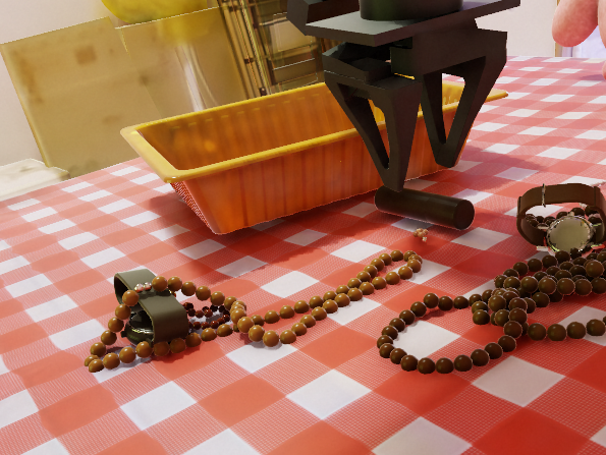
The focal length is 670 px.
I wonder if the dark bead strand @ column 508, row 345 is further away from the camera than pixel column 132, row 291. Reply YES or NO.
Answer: NO.
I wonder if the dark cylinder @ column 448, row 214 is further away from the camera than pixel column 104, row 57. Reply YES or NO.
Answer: NO.
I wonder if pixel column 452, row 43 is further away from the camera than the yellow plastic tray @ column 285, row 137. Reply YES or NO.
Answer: NO.
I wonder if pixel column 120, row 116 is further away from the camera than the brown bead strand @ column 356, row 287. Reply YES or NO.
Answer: YES.
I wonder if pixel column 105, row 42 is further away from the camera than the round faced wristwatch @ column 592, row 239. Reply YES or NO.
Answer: YES.
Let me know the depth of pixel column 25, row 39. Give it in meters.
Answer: Roughly 1.933 metres from the viewpoint.
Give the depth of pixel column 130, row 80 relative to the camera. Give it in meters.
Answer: Close to 2.113 metres.
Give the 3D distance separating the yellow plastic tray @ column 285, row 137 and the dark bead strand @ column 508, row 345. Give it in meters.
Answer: Close to 0.384 metres.
